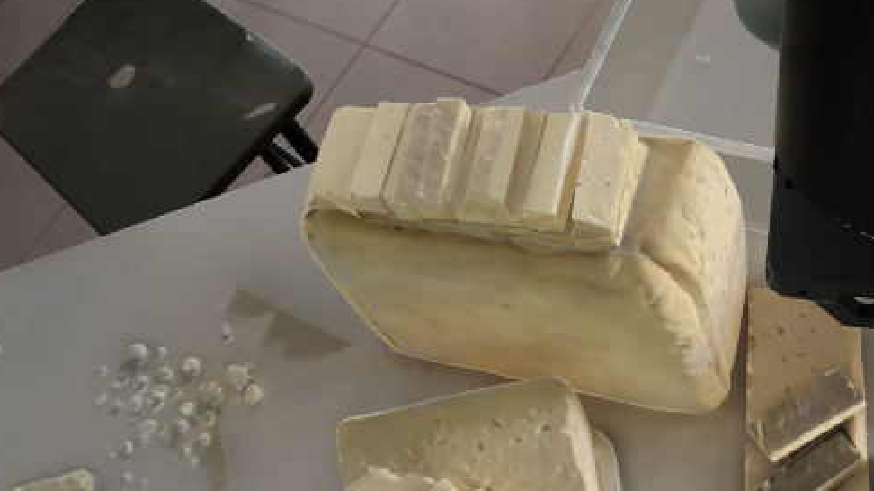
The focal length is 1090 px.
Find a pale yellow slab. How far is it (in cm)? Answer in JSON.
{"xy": [802, 407], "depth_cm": 48.7}
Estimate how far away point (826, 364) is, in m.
0.505
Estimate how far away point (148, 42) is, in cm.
126.5
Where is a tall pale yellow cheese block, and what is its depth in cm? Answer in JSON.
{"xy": [678, 317], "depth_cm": 43.4}
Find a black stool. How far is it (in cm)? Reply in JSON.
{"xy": [135, 110], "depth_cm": 121.8}
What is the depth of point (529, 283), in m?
0.447
